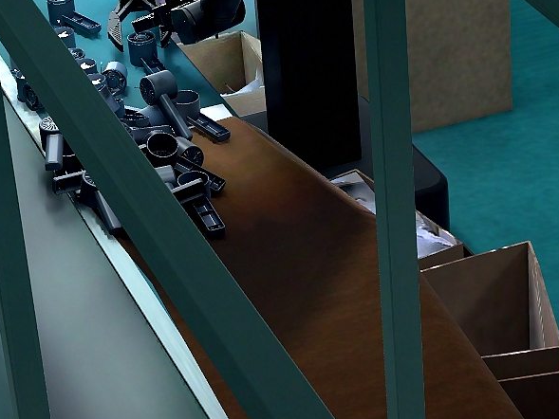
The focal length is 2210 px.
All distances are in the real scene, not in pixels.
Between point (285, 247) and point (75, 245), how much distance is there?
0.402 meters

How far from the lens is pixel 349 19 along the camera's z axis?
495.4cm

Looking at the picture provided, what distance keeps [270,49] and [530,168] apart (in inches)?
39.16

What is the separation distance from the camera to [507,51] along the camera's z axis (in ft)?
19.358

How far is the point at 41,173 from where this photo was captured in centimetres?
440.1

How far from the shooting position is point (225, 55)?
5.892 meters

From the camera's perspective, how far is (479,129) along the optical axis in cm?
590.3

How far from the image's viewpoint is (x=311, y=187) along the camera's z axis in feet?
13.921

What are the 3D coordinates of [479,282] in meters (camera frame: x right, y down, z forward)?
(0.406, 0.149, 4.484)

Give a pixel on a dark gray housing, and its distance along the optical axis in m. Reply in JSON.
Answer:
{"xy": [75, 185], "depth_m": 4.259}

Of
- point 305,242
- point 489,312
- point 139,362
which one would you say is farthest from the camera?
point 489,312

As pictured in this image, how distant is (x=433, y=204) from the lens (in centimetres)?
499.3

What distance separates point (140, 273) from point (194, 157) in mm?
375

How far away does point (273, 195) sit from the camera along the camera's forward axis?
4.224 meters

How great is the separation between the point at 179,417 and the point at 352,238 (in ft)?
1.992

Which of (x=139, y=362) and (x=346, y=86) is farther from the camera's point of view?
(x=346, y=86)

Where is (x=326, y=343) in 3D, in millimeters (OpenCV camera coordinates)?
(79, 228, 3757)

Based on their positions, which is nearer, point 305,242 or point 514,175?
point 305,242
